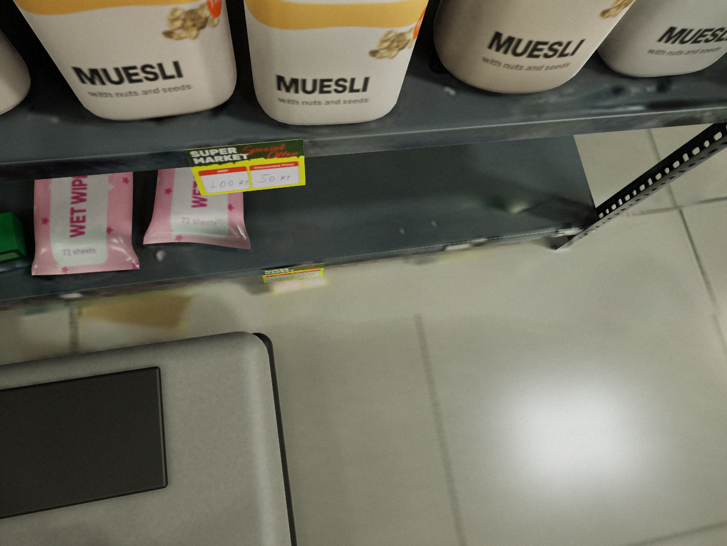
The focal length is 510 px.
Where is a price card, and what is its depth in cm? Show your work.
Location: (223, 172)
Endpoints: (192, 172), (304, 162)
Span in pixels = sqrt((304 - 192)^2 + (172 - 162)^2) = 112 px
Actual span ≈ 10.2 cm
Distance from the camera = focal length * actual span / span in pixels = 510 * 10.2 / 112 = 46.4 cm
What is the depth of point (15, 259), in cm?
76.6
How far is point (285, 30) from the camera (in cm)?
34.6
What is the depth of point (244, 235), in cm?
79.7
